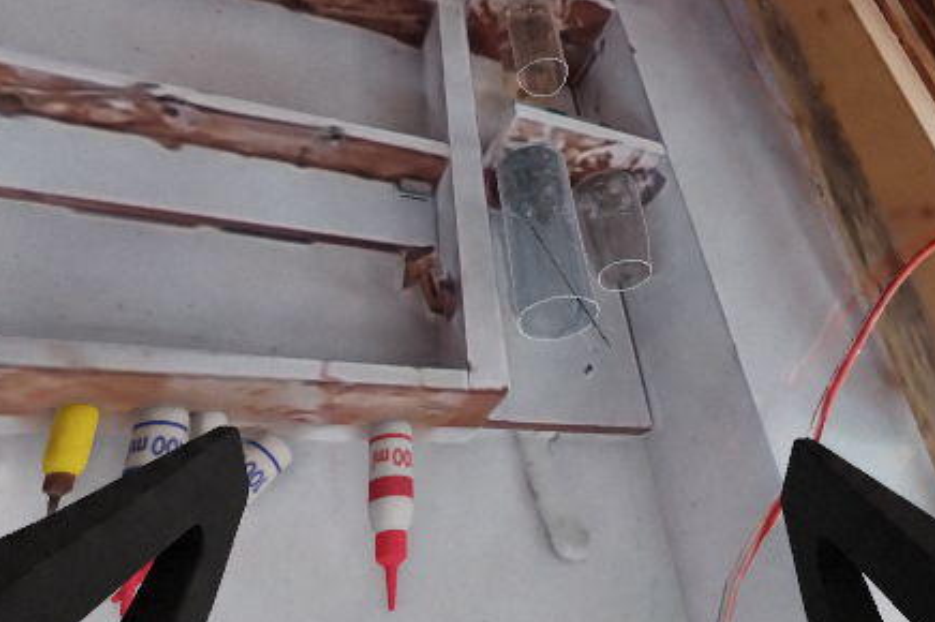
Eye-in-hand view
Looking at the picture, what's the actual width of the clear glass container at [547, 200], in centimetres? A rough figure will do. 8 centimetres
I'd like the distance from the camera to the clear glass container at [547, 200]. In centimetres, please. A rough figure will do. 71 centimetres
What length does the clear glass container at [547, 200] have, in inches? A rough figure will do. 9 inches
